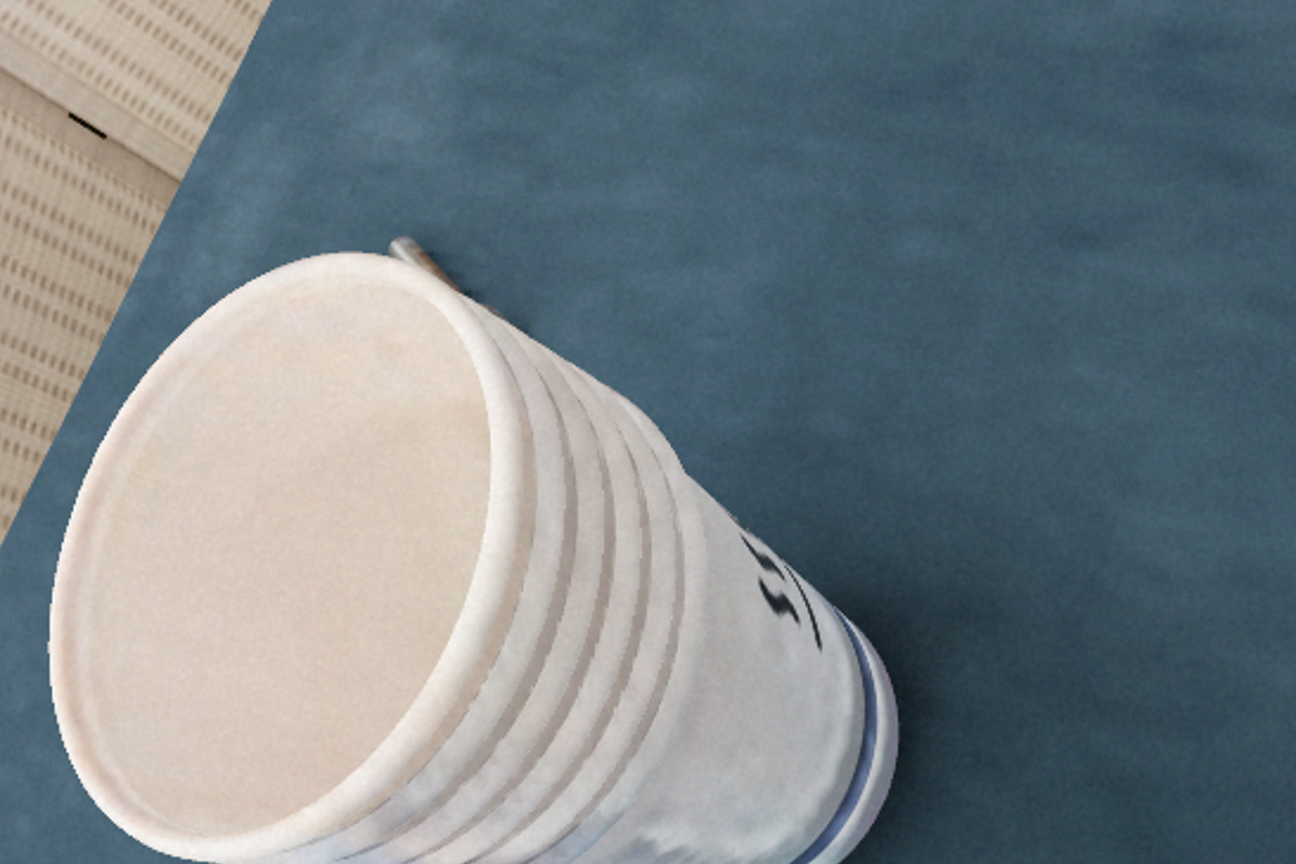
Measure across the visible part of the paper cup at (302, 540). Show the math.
Real size ≈ 7.3 cm
Edges: (149, 847), (435, 277)
Size in the image = √((435 - 149)² + (847 - 277)²) = 638 px
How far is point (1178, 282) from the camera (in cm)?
27.3
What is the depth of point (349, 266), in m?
0.205
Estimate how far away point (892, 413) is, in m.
0.296
